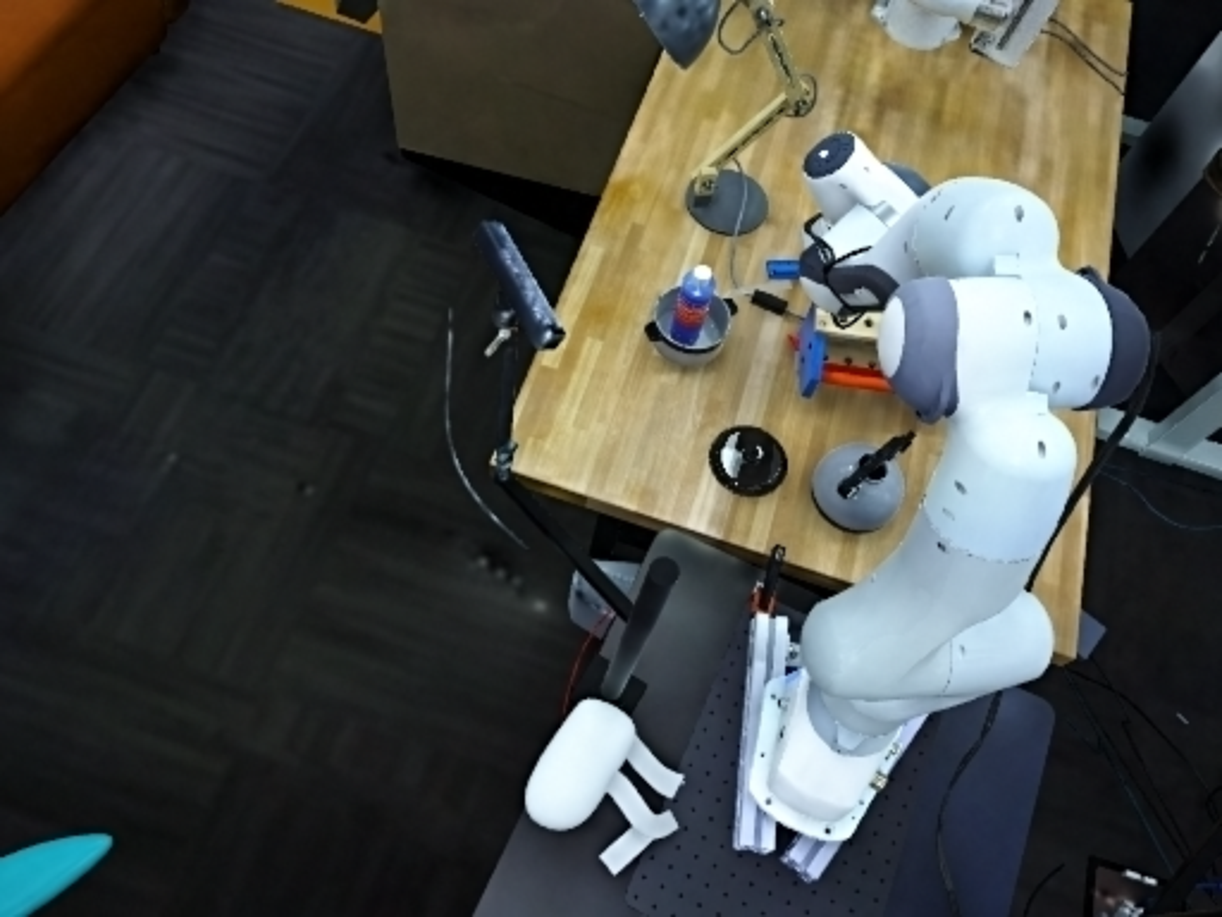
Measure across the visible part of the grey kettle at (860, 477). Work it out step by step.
Real size: about 13.3 cm
Opposite edges: (814, 468), (904, 486)
Size in pixels = sqrt((904 - 814)^2 + (486 - 468)^2) = 92 px
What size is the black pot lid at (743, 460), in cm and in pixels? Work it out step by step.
Real size: about 12.1 cm
Opposite edges: (709, 460), (787, 460)
Size in pixels = 787 - 709 = 78 px
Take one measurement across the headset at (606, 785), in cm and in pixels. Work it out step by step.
Real size: about 19.6 cm
Opposite edges: (548, 745), (672, 832)
Size in pixels = sqrt((672 - 548)^2 + (832 - 745)^2) = 151 px
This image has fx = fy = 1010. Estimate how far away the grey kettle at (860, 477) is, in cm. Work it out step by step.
Depth = focal length * real size / size in pixels = 1010 * 13.3 / 92 = 146.0 cm
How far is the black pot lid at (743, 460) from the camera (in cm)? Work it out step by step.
Depth = focal length * real size / size in pixels = 1010 * 12.1 / 78 = 156.7 cm
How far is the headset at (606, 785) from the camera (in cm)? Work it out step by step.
Depth = focal length * real size / size in pixels = 1010 * 19.6 / 151 = 131.1 cm
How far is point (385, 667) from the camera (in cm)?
212.0
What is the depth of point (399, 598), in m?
2.191
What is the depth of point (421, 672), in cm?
212.3
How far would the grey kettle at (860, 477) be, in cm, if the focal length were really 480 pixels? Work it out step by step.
Depth = focal length * real size / size in pixels = 480 * 13.3 / 92 = 69.4 cm
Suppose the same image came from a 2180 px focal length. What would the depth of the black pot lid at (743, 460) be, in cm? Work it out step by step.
Depth = focal length * real size / size in pixels = 2180 * 12.1 / 78 = 338.2 cm
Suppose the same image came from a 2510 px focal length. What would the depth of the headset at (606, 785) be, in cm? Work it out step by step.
Depth = focal length * real size / size in pixels = 2510 * 19.6 / 151 = 325.8 cm
